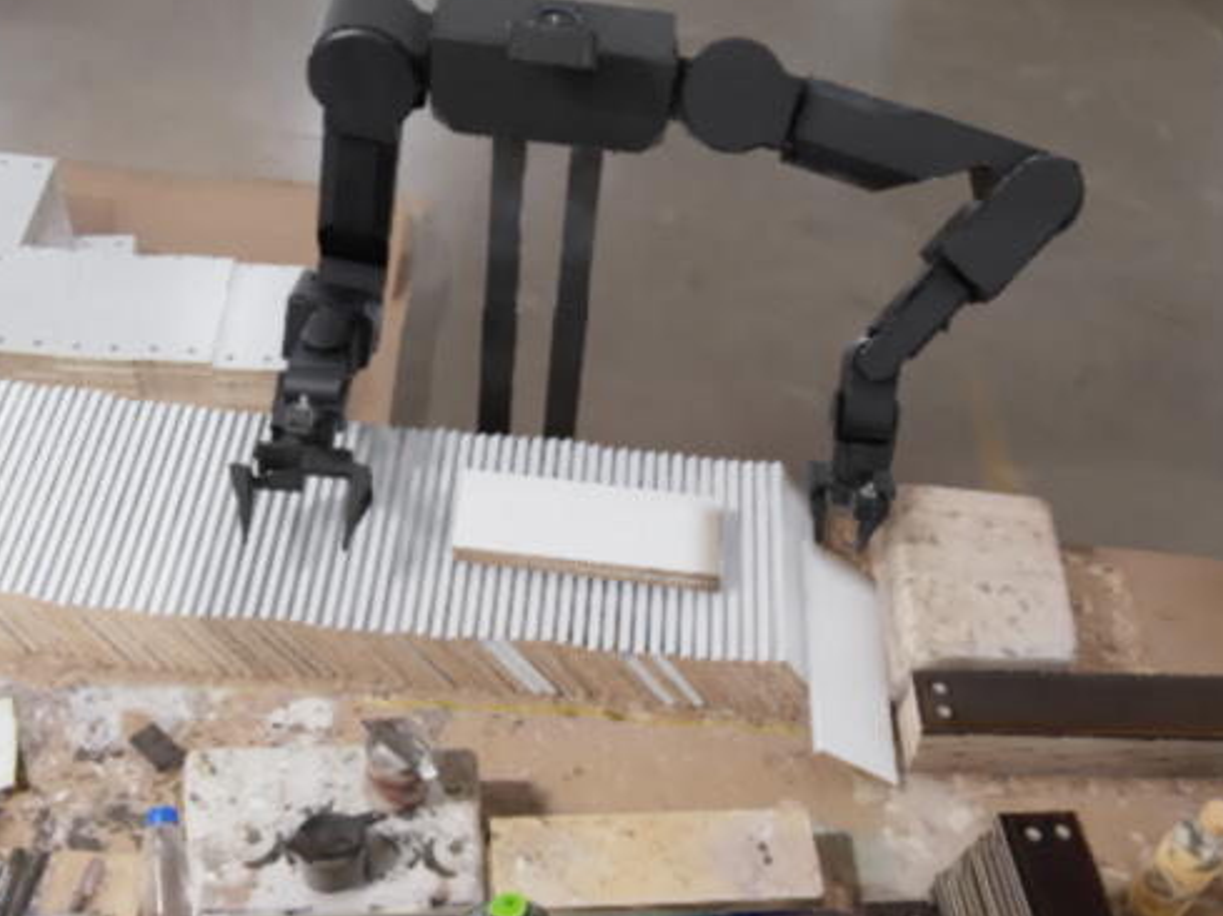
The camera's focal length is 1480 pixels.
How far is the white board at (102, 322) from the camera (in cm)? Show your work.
Physical size ~ 13.3 cm
Endpoints: (67, 318), (142, 328)
Size in pixels = sqrt((142 - 67)**2 + (328 - 318)**2) = 76 px
Depth = focal length * physical size / size in pixels = 1480 * 13.3 / 76 = 259.0 cm
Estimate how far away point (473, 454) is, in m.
1.76
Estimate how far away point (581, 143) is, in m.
1.64
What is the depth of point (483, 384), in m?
2.05
